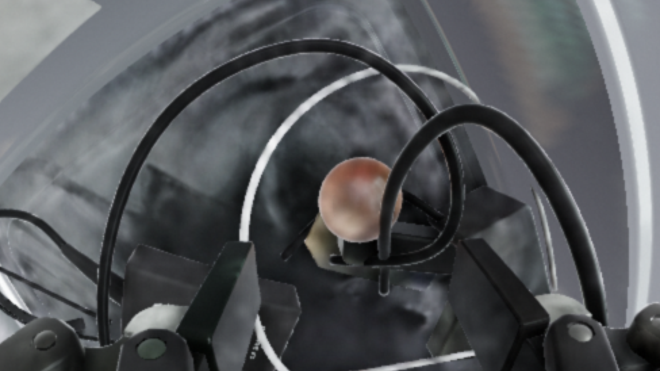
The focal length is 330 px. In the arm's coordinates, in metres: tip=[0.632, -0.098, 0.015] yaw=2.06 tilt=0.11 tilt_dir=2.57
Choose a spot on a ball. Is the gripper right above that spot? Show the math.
Ball: pixel (341, 202)
Going straight down, the gripper lands at: (346, 228)
Offset right in the image ≈ -0.002 m
Offset up in the image ≈ 0.010 m
Image right, in the arm's axes = (cos(yaw), sin(yaw)) = (cos(2.06), sin(2.06)) = (-0.470, 0.883)
Image up, in the arm's axes = (-sin(yaw), cos(yaw)) = (-0.883, -0.470)
Move = offset right × image right + offset up × image up = -0.002 × (-0.470, 0.883) + 0.010 × (-0.883, -0.470) = (-0.008, -0.006) m
Goal = tip + move = (0.632, -0.098) + (-0.008, -0.006) = (0.624, -0.104) m
Distance to move = √((-0.008)² + (-0.006)²) = 0.010 m
Lined up (within 0.02 m)? 0.010 < 0.02, so yes
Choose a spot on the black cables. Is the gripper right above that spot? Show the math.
Black cables: pixel (483, 207)
Going straight down, the gripper lands at: (346, 228)
Offset right in the image ≈ 0.069 m
Offset up in the image ≈ -0.004 m
Image right, in the arm's axes = (cos(yaw), sin(yaw)) = (cos(2.06), sin(2.06)) = (-0.470, 0.883)
Image up, in the arm's axes = (-sin(yaw), cos(yaw)) = (-0.883, -0.470)
Move = offset right × image right + offset up × image up = 0.069 × (-0.470, 0.883) + (-0.004) × (-0.883, -0.470) = (-0.029, 0.063) m
Goal = tip + move = (0.632, -0.098) + (-0.029, 0.063) = (0.603, -0.035) m
Distance to move = √((-0.029)² + 0.063²) = 0.069 m
Lined up (within 0.02 m)? 0.069 ≥ 0.02, so no
